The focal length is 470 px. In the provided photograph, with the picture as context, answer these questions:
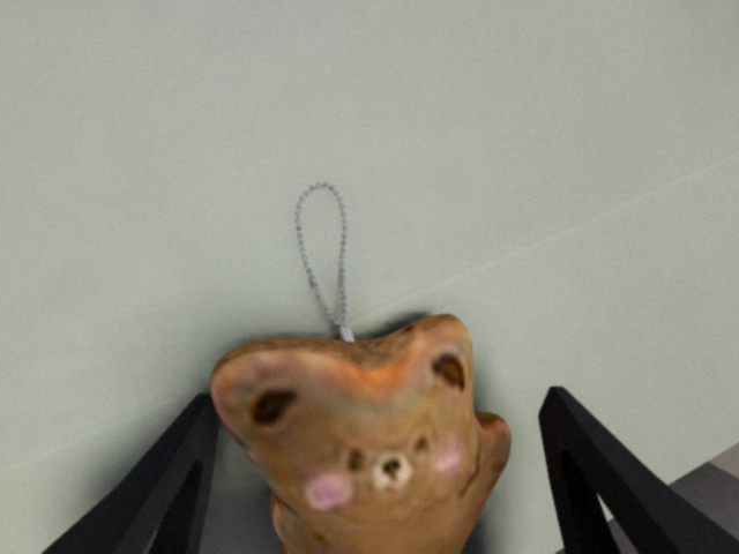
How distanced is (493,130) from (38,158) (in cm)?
13.8

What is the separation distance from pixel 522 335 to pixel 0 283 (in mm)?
165

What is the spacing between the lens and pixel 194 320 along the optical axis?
144mm

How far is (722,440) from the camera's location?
0.199 metres

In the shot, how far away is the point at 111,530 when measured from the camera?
0.263 ft

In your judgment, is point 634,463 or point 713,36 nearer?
point 634,463

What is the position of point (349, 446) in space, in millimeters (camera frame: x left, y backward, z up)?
(5, -117, -42)

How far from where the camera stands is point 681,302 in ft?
0.607

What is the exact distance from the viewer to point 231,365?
0.118 meters

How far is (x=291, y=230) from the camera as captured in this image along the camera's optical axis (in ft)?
0.483

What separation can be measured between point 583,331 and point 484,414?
0.184ft

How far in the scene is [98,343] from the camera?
0.138m

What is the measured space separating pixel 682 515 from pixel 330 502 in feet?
0.250

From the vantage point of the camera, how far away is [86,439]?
14.1 centimetres

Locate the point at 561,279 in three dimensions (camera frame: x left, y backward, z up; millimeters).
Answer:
(-70, -172, -1)

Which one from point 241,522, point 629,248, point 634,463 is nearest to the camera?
point 634,463
